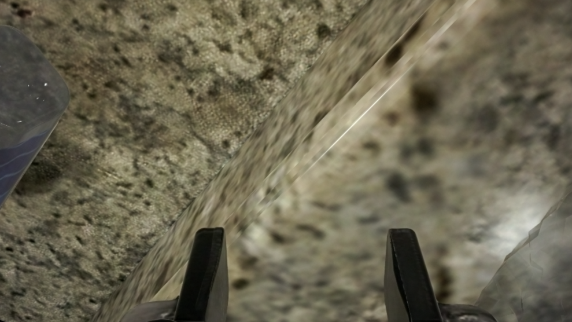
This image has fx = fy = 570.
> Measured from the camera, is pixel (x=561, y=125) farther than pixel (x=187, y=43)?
No
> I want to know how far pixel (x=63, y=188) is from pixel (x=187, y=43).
5.6in
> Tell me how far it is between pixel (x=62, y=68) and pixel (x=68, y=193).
3.8in
